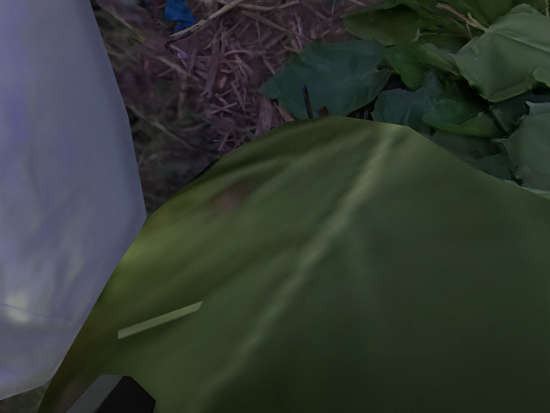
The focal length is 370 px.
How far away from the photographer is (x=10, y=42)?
162 millimetres

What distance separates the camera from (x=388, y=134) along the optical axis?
101mm

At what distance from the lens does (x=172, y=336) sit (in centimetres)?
8.2

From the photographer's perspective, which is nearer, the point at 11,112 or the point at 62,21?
the point at 11,112

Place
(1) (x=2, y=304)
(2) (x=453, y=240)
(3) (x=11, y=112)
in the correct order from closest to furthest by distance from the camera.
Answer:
(2) (x=453, y=240) → (1) (x=2, y=304) → (3) (x=11, y=112)

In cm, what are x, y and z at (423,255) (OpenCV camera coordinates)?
(2.6, 0.8, 6.4)

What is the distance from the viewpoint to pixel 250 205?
10.7 cm

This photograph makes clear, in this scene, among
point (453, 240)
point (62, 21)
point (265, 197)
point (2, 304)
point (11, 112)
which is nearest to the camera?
point (453, 240)

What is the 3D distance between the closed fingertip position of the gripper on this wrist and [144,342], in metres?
0.030

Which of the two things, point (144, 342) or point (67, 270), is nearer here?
point (144, 342)

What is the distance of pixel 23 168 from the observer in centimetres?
15.8

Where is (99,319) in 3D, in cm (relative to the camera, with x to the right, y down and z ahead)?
(-4.6, 3.0, 9.8)

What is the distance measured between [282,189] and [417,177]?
3.8cm

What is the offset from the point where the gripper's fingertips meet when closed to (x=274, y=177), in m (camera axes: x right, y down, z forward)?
(0.004, -0.054, 0.027)

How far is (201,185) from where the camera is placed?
0.426 ft

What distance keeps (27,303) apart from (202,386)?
0.111 metres

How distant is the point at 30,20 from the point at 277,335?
18.5 centimetres

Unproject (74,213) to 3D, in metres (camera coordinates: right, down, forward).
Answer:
(-0.093, 0.003, 0.171)

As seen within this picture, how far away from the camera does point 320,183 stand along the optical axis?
3.94 inches

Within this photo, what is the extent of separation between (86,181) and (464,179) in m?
0.169

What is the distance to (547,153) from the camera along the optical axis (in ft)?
1.167

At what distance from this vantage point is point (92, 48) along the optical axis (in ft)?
0.637

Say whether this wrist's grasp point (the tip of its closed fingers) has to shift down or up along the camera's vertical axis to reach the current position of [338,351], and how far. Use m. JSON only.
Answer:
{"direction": "up", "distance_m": 0.023}

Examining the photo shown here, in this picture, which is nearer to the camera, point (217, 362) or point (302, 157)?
point (217, 362)

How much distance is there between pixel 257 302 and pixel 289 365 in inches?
0.75

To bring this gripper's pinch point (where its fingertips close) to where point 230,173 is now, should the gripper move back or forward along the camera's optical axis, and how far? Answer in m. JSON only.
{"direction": "forward", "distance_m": 0.042}

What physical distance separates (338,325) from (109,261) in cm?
15.5
